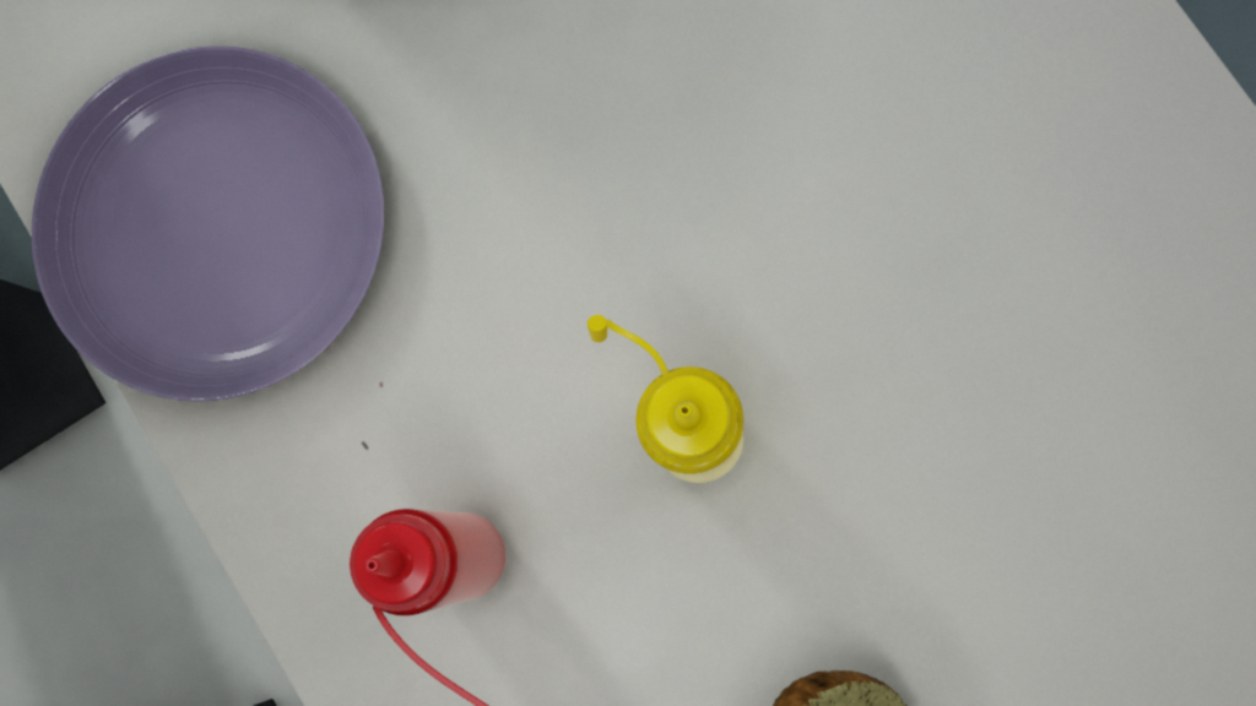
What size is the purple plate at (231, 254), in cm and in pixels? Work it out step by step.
True span ~ 19.6 cm
Edges: (207, 46), (207, 400)
Apparent span = 400 - 46 = 354 px
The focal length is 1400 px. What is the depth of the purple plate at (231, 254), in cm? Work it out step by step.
Distance = focal length * true span / apparent span = 1400 * 19.6 / 354 = 77.5 cm
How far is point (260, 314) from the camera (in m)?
0.77
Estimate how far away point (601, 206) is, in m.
0.77
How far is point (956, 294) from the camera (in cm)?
74.3
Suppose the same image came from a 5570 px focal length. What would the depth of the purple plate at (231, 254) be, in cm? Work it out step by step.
Distance = focal length * true span / apparent span = 5570 * 19.6 / 354 = 308.4 cm
